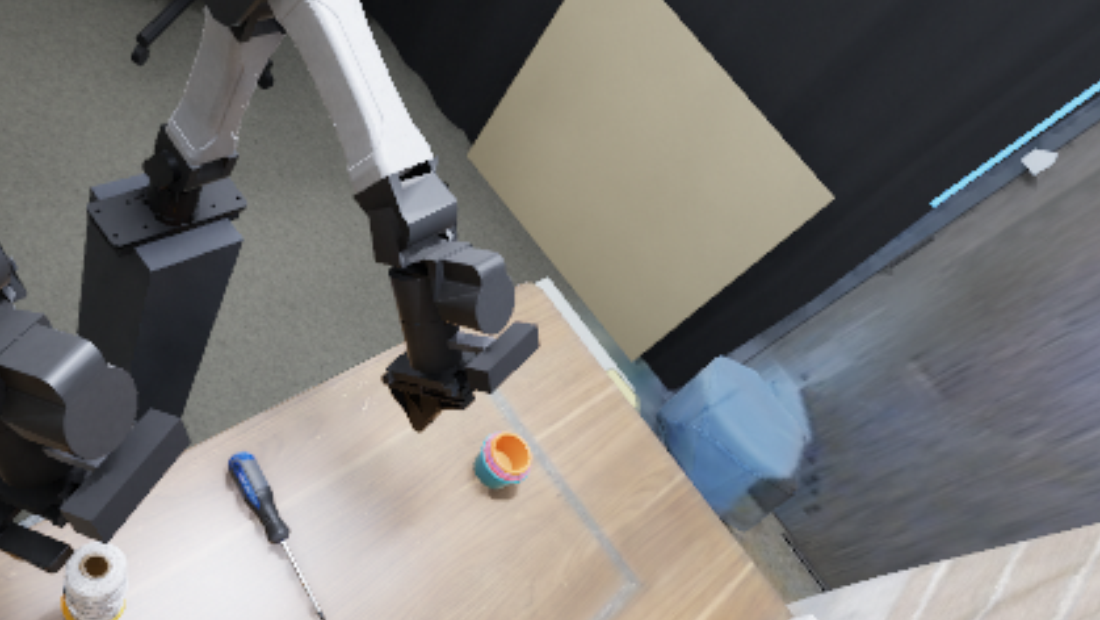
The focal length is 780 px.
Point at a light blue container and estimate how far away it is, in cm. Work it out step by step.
Location: (728, 429)
Endpoints: (690, 383), (783, 504)
Size in pixels = √((783 − 690)² + (504 − 383)²) = 153 px
True size ≈ 42.7 cm
Distance = focal length × true size ÷ size in pixels = 780 × 42.7 ÷ 153 = 217.7 cm
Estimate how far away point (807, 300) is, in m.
2.141
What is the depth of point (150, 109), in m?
2.212
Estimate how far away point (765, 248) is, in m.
2.127
